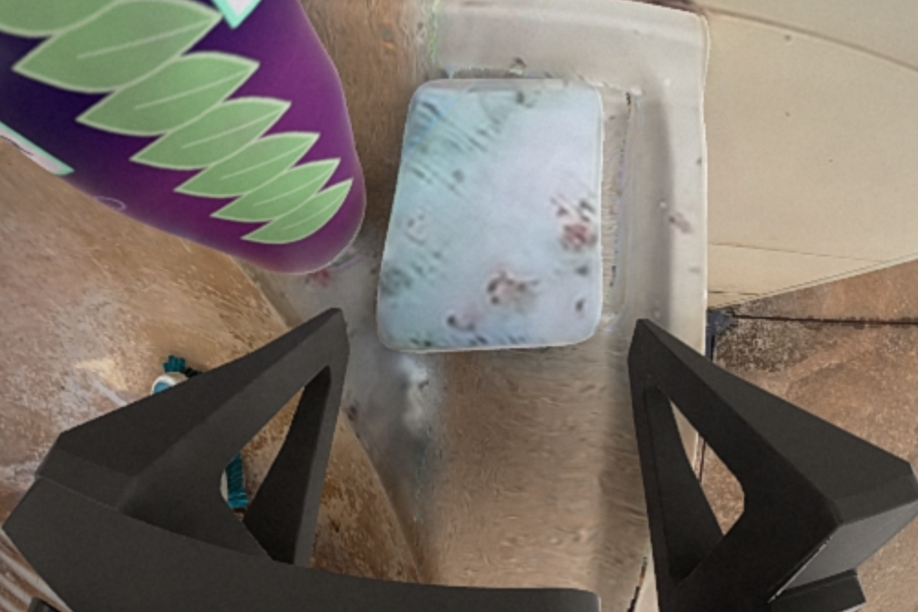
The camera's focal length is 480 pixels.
In the gripper frame, what's the up/down move from the current aim to point <614, 92>? Measure in cm. A rough figure will do. Answer: up by 5 centimetres
How far should I advance the hand so its fingertips are level with the soap bar? Measure in cm. A rough figure will do. Answer: 2 centimetres
What's the hand-relative offset to point <902, 37>? Measure in cm. A rough figure will do. Answer: right by 14 centimetres / up by 8 centimetres / forward by 5 centimetres
how far from point <303, 319> are the gripper tips right now
Measure in cm. A rough figure will do. Answer: 6 centimetres
Wrist camera view: which way, up or down, to aim the gripper at the soap bar? Answer: up
How far to the left or right of where the gripper is pointing is point <614, 92>? Measure in cm. A rough figure will do. Answer: right by 4 centimetres
I want to know how far point <614, 92> is from the camera. Measure in cm. A rough figure will do. Answer: 15 centimetres
